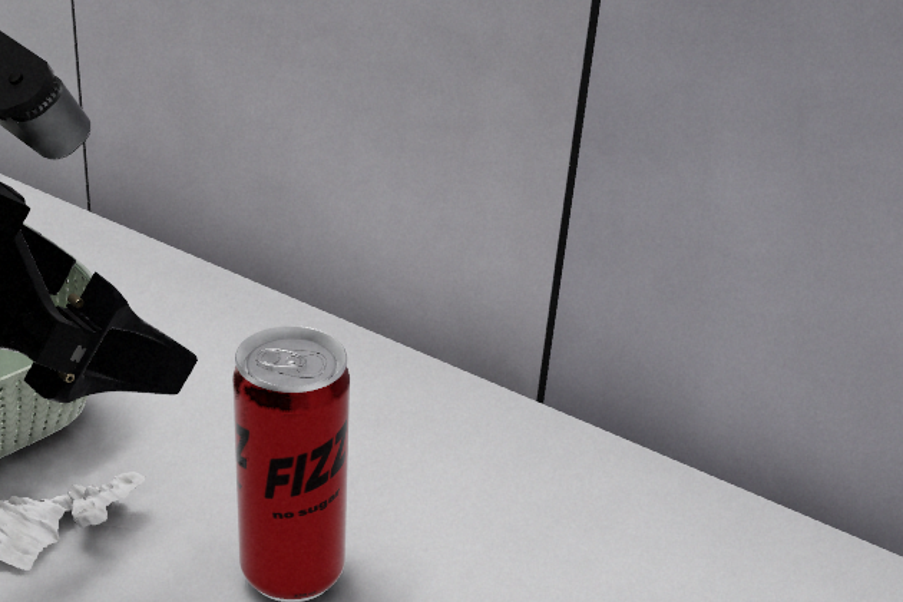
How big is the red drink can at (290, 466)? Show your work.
True span: about 14.8 cm
Opposite edges: (290, 325), (290, 601)
Apparent span = 601 - 325 = 276 px
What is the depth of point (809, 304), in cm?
83.2
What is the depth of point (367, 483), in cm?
86.7
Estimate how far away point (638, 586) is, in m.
0.816
